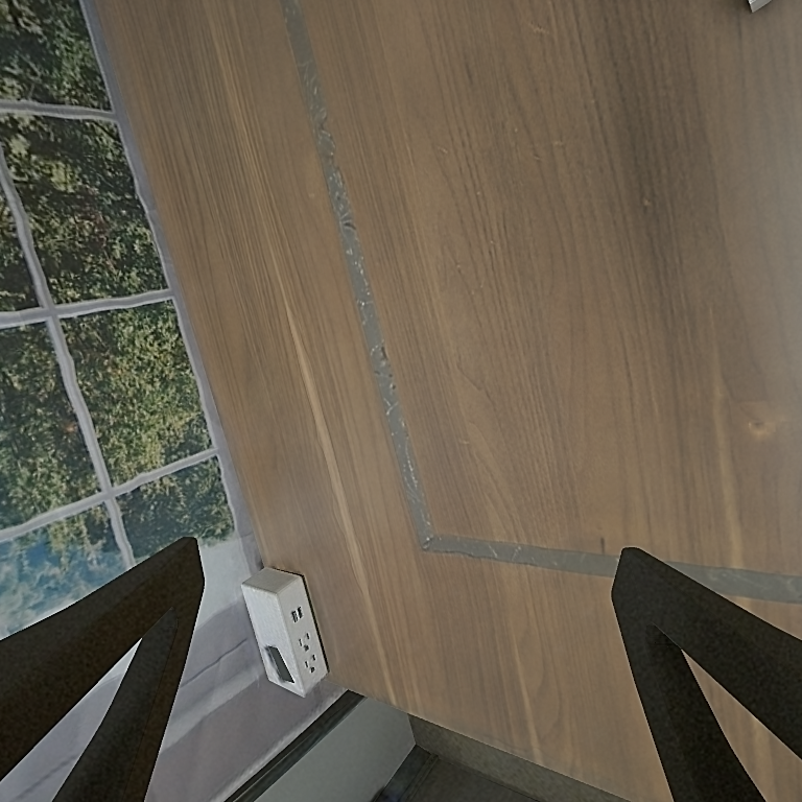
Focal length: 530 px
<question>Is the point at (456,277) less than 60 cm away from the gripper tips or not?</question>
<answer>Yes</answer>
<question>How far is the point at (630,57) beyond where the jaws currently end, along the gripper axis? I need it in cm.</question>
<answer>27 cm forward.</answer>
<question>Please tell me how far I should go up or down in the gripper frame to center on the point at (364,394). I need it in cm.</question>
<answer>Go 13 cm down.</answer>
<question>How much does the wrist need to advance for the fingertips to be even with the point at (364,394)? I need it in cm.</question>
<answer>Roughly 36 cm ahead of the tips.</answer>
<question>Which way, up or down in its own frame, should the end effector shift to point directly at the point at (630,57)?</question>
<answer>Move up.</answer>
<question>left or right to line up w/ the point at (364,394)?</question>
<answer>Hmm, left.</answer>
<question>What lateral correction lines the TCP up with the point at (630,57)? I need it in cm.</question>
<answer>Estimate: 13 cm right.</answer>
